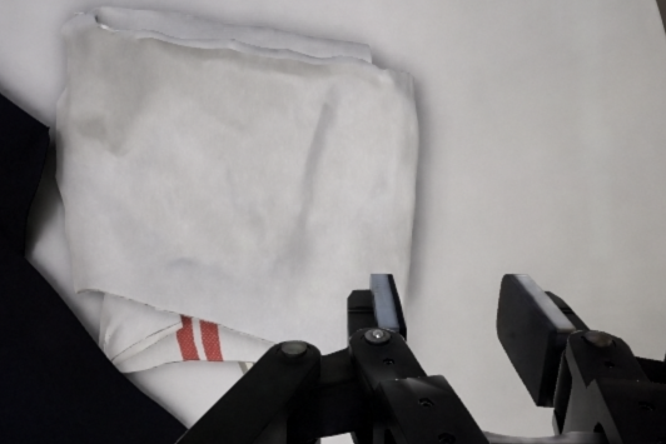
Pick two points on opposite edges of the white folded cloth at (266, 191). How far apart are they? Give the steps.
Actual span ≈ 18.1 cm
Edge pixels: (58, 188), (415, 194)
Apparent span = √((415 - 58)² + (194 - 188)²) = 357 px
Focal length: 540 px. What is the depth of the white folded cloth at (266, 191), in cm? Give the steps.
Depth = focal length · actual span / apparent span = 540 · 18.1 / 357 = 27.4 cm
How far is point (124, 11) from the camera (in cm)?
24.6
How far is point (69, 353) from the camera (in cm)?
31.4
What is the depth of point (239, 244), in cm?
27.3
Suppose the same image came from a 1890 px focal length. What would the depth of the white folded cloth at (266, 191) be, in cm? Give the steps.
Depth = focal length · actual span / apparent span = 1890 · 18.1 / 357 = 95.8 cm
